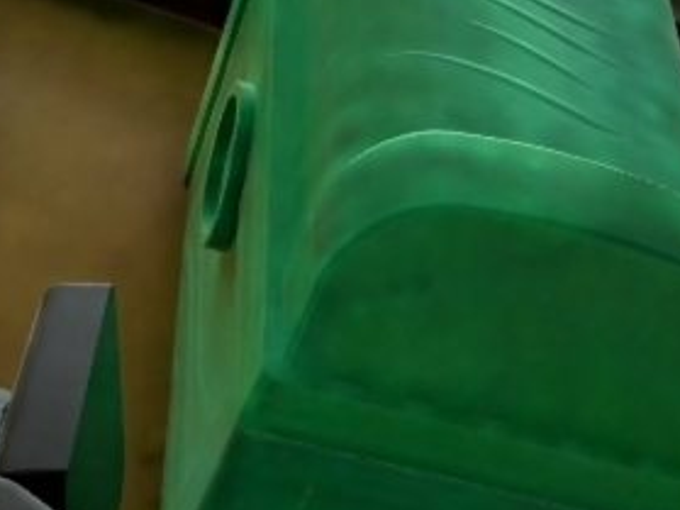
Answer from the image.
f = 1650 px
<question>Depth to the spot at [325, 269], please. Answer in centimeters.</question>
<answer>22.3 centimetres</answer>
<question>Relative to the camera, is the spot at [654, 184] farther off than the spot at [103, 198]? Return a boolean.</question>
<answer>false</answer>
<question>How far is the spot at [464, 91] from me, looking through this camera? Answer in centimeters.</question>
<answer>24.3 centimetres</answer>
<question>What depth does the camera see the spot at [513, 281] at? Answer in centimeters.</question>
<answer>22.7 centimetres</answer>
<question>Compute the depth of the spot at [410, 430] in camera coordinates. Answer in centimeters.</question>
<answer>23.1 centimetres</answer>
<question>What is the distance between the spot at [447, 198] and the spot at [654, 184], measured point to point? Answer in centimeters.</question>
<answer>3.6 centimetres</answer>
<question>So how far away from us is the spot at [447, 198] in this picture? Answer in centimeters.</question>
<answer>22.2 centimetres</answer>
